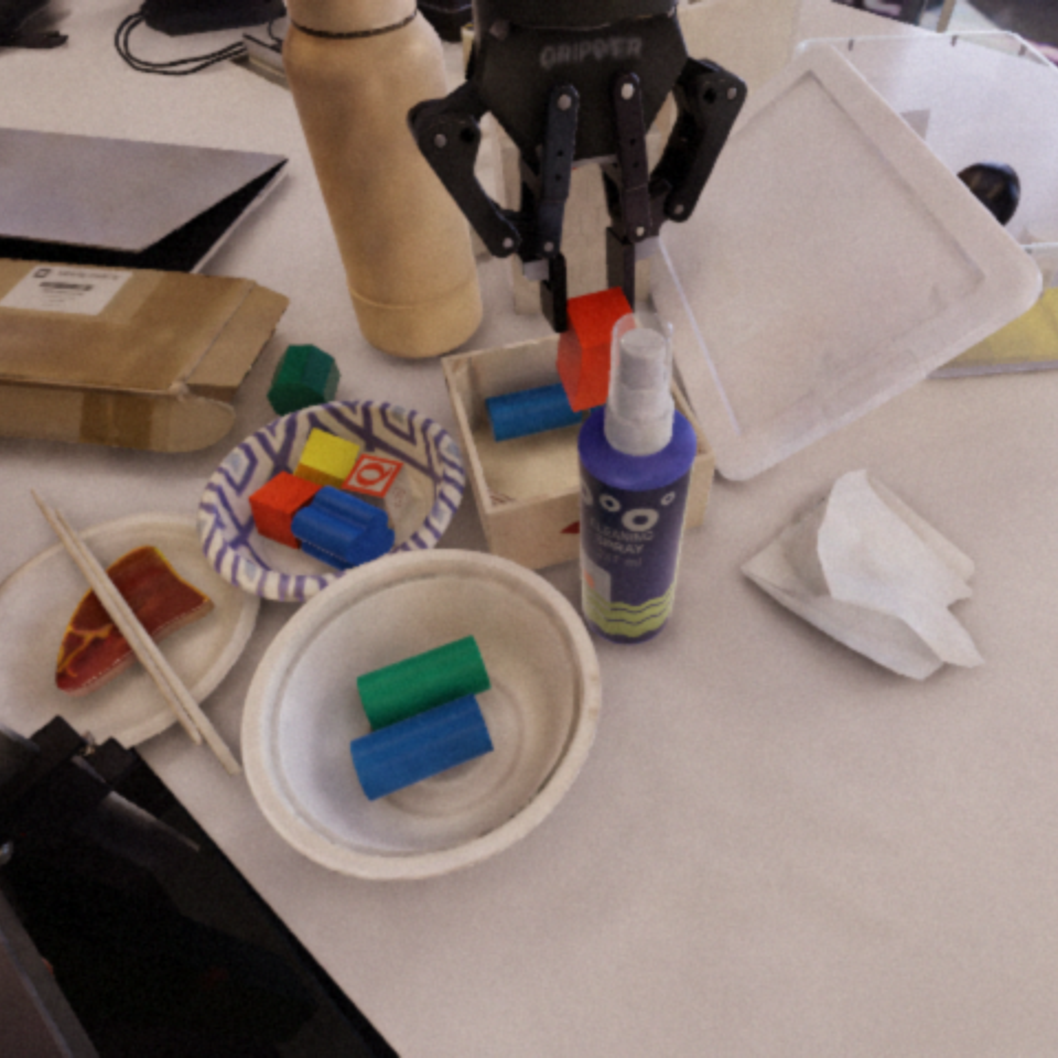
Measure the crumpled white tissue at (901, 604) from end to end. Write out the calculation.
True size ≈ 12.3 cm
Edge pixels: (800, 517), (973, 665)
Apparent size = sqrt((973 - 800)^2 + (665 - 517)^2) = 228 px
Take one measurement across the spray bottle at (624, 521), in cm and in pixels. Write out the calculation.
True size ≈ 4.8 cm
Edge pixels: (580, 521), (685, 521)
Apparent size = 685 - 580 = 105 px
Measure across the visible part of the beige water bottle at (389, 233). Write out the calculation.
True size ≈ 20.0 cm
Edge pixels: (358, 31), (409, 356)
Apparent size = sqrt((409 - 358)^2 + (356 - 31)^2) = 329 px
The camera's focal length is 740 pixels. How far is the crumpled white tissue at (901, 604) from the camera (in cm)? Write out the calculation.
Depth = focal length * true size / apparent size = 740 * 12.3 / 228 = 39.9 cm
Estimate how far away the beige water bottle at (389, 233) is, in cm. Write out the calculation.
Depth = focal length * true size / apparent size = 740 * 20.0 / 329 = 45.0 cm
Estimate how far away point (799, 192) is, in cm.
53.2
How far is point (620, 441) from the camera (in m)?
0.296
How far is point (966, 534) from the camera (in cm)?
45.2
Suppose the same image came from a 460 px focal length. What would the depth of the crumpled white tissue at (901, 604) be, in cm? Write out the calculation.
Depth = focal length * true size / apparent size = 460 * 12.3 / 228 = 24.8 cm
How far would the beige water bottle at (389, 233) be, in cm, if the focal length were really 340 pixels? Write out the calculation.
Depth = focal length * true size / apparent size = 340 * 20.0 / 329 = 20.7 cm
